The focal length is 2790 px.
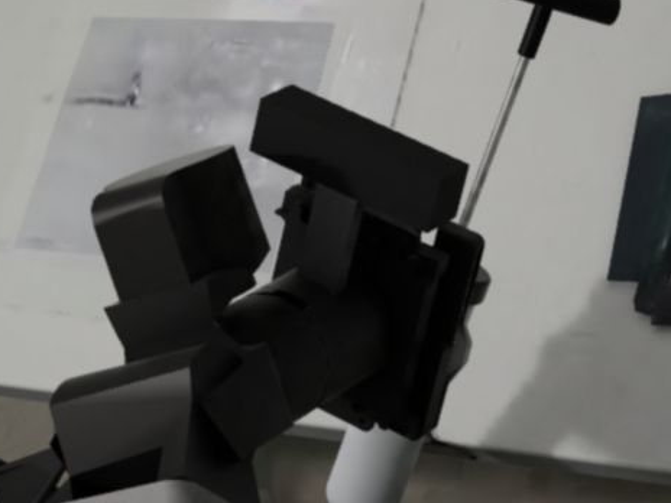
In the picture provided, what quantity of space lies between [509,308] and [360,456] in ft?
0.446

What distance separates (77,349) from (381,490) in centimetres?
28.9

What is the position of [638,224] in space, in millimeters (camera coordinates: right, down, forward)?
(151, -13, 1385)

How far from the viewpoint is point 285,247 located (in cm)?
123.2

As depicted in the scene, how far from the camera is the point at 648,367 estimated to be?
1355 millimetres

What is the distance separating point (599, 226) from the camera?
140.0cm

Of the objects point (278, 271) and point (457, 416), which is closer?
point (278, 271)

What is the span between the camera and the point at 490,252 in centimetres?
142.9

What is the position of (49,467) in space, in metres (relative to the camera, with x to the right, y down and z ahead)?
(-0.136, 0.103, 1.333)

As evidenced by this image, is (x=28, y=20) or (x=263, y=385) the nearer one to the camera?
(x=263, y=385)

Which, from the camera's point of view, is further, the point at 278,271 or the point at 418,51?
the point at 418,51

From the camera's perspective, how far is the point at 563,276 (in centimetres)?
140.0

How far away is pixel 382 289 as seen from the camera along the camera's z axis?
121.0 centimetres

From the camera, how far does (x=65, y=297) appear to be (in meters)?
1.569

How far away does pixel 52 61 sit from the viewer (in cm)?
164.2

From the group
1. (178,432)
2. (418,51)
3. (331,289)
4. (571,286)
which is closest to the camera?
(178,432)

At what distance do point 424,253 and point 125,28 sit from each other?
467 mm

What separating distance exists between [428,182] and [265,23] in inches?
17.26

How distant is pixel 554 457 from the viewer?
1.367m

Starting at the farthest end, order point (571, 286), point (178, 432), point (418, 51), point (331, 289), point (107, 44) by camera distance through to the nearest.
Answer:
point (107, 44) → point (418, 51) → point (571, 286) → point (331, 289) → point (178, 432)

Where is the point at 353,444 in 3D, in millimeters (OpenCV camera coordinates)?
(9, 92, 1323)

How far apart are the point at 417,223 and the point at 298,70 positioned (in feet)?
1.310

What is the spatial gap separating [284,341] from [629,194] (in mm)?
306
